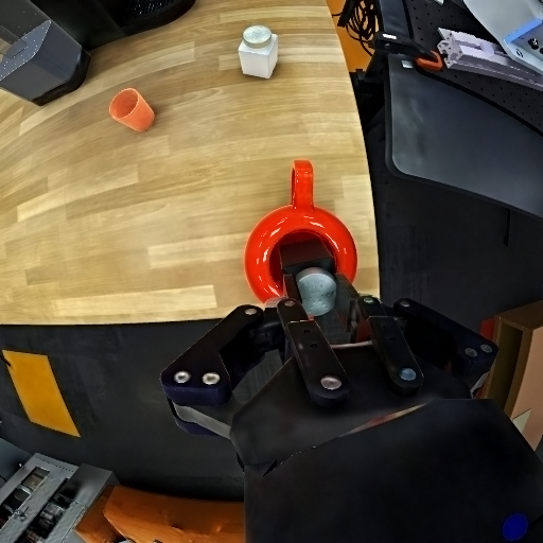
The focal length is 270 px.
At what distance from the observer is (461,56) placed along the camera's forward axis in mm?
198

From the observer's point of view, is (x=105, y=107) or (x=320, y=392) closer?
(x=320, y=392)

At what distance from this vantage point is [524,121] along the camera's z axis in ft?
0.79

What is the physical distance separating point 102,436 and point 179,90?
5.936ft

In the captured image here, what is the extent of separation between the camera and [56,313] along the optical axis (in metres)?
0.31

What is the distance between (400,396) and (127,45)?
1.630 ft

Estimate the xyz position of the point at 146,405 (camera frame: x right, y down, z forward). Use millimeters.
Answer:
(-638, 687, 1137)

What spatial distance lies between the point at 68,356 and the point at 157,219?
139.9 cm

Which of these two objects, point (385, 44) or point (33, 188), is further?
point (33, 188)

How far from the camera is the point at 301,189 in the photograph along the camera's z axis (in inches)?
7.94

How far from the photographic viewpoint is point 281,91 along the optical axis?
0.878 feet

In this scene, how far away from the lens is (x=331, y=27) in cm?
25.1

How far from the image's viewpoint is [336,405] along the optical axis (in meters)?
0.07

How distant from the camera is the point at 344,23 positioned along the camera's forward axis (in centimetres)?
40.7

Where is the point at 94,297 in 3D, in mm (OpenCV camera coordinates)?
(-239, 35, 304)

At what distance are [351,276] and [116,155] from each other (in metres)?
0.32
